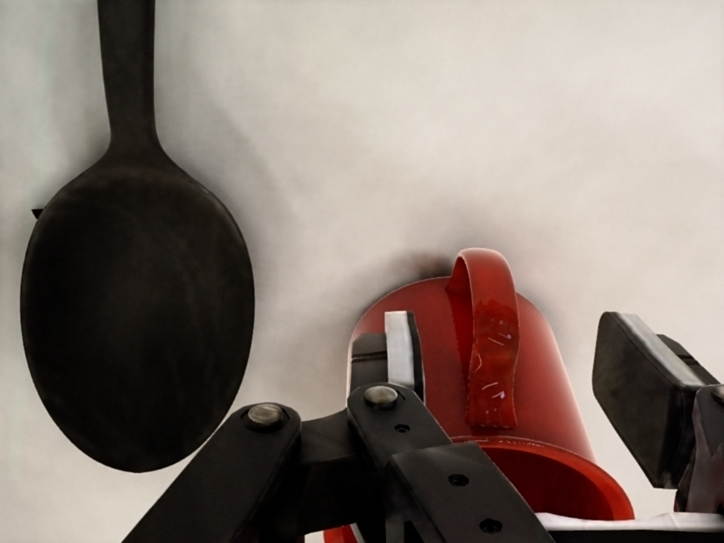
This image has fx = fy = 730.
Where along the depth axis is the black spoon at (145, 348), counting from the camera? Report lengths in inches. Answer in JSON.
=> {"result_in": 10.3}
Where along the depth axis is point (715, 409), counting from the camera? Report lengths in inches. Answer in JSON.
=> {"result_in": 4.7}
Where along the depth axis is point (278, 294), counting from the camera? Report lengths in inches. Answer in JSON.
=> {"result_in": 10.5}
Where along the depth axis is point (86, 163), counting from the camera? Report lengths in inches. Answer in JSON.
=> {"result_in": 9.3}
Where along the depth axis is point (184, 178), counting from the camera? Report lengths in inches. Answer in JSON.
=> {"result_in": 8.5}
